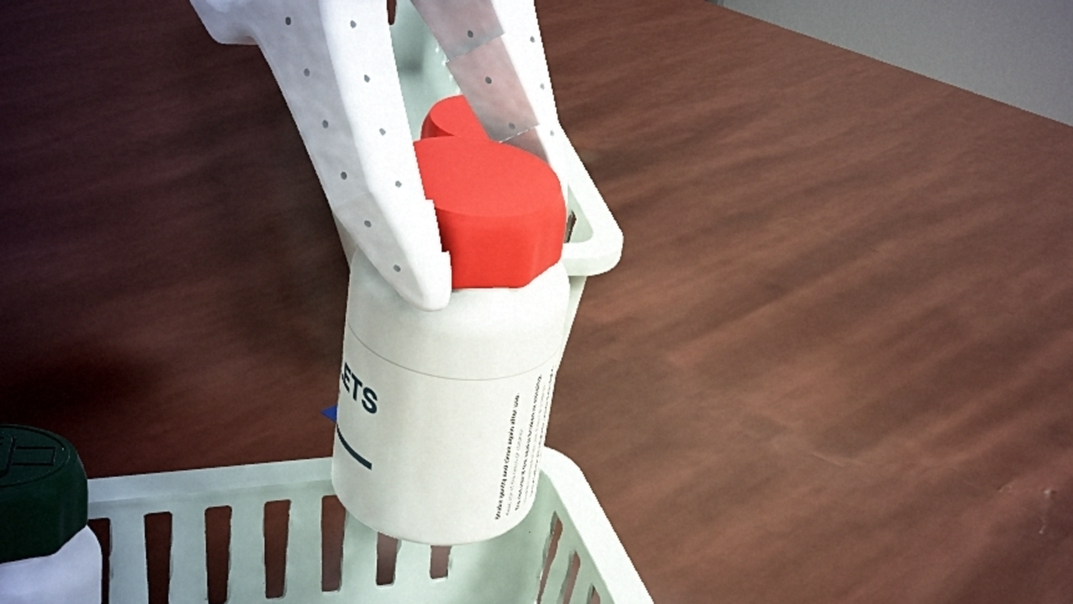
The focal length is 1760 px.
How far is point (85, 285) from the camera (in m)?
0.58
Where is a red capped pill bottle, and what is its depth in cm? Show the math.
Location: (432, 481)
Opposite edges: (339, 388), (550, 408)
Size in pixels = sqrt((550 - 339)^2 + (408 - 388)^2) = 212 px
Physical size: about 4.4 cm
Depth = focal length * physical size / size in pixels = 1760 * 4.4 / 212 = 36.5 cm
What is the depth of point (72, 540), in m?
0.37
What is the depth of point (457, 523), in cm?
36.9
